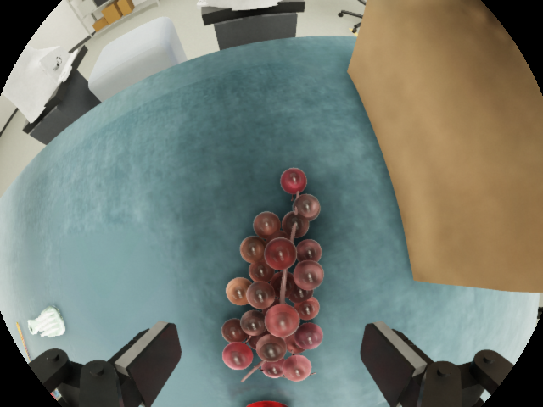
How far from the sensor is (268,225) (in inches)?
5.28

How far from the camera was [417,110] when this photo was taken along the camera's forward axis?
0.345 feet

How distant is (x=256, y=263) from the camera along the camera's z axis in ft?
0.43

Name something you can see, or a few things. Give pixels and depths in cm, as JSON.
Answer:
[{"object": "grapes", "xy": [265, 256], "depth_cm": 11.5}]

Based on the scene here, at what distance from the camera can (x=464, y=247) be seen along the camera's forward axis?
0.08m

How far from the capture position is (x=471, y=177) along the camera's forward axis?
0.07 metres

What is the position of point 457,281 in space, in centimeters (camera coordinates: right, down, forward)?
(12.4, 5.2, 8.6)

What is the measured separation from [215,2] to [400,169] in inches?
14.26

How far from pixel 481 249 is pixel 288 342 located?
0.14 metres

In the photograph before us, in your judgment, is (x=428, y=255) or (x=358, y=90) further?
(x=358, y=90)

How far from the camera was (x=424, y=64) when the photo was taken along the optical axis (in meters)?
0.08

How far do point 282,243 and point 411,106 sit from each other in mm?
134

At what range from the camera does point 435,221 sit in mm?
112

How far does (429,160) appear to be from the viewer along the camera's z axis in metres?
0.11

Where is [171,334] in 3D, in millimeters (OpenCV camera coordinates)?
(-43, 56, 66)

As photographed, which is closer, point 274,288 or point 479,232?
point 479,232

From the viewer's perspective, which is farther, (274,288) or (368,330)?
(274,288)

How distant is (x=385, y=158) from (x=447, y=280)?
11.8cm
